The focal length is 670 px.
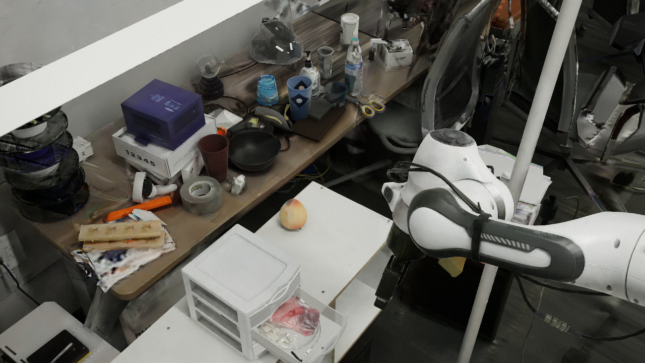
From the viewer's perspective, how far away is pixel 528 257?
0.866 metres

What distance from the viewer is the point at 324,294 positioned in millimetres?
1631

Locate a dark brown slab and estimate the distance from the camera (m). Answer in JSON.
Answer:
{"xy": [315, 125], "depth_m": 2.236}

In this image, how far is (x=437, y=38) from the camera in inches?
103.93

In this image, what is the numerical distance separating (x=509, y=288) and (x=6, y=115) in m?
2.089

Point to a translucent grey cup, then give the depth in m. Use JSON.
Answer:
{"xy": [324, 62], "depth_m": 2.412}

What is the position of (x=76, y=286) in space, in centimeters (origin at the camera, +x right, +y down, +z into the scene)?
(-78.7, 33.6, 215.2)

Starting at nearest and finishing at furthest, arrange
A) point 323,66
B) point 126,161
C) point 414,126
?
point 126,161 → point 323,66 → point 414,126

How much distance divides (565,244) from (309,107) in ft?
4.882

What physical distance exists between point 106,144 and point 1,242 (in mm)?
452

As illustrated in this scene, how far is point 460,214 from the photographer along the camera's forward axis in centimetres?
92.0

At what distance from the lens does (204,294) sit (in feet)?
4.872

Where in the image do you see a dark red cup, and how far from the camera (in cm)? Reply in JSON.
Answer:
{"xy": [212, 162], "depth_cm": 196.7}

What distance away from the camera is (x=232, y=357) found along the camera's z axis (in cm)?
150.1

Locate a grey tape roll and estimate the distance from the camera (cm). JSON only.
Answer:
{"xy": [196, 187], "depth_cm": 197.8}

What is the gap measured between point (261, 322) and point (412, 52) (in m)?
1.505

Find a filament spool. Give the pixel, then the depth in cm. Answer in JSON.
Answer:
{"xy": [51, 131], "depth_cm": 178.1}

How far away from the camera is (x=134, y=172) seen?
207.7cm

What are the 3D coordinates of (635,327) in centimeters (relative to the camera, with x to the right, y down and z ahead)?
(118.0, 55.3, 254.0)

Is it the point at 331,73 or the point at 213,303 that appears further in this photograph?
the point at 331,73

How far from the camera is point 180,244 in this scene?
6.081 feet

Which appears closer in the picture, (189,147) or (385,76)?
(189,147)
